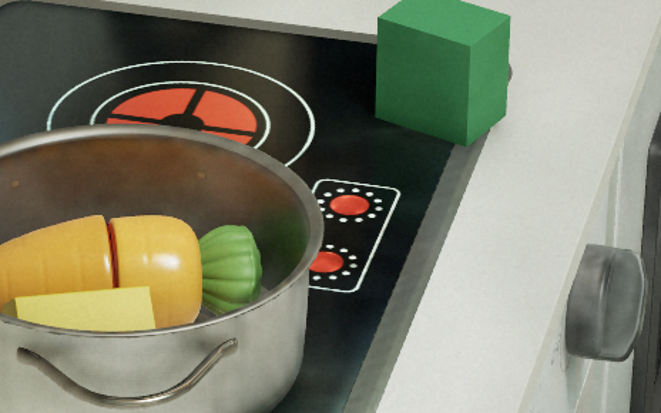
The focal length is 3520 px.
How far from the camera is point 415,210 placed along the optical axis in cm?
115.8

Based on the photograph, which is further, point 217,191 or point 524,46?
point 524,46

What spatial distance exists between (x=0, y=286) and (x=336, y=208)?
0.466 feet

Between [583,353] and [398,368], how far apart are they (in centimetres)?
16.6

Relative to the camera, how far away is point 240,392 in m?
1.025

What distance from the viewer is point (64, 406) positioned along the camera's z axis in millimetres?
1012

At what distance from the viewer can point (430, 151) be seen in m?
1.192

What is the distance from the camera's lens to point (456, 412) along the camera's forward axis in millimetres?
1063

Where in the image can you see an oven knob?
[597, 281]

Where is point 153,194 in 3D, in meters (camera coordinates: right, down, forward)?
(-0.056, -0.004, 1.104)

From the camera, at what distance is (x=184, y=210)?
3.622 feet

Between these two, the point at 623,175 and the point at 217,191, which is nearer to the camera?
the point at 217,191

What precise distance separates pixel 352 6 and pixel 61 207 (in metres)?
0.221

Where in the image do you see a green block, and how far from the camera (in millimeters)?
(459, 53), 1178 millimeters

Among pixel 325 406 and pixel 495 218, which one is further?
pixel 495 218

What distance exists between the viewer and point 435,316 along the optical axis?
110.9 cm

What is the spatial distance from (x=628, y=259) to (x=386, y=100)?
0.350 ft

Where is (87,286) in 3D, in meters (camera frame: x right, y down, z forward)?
(-0.073, 0.024, 1.059)

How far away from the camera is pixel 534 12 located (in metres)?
1.287
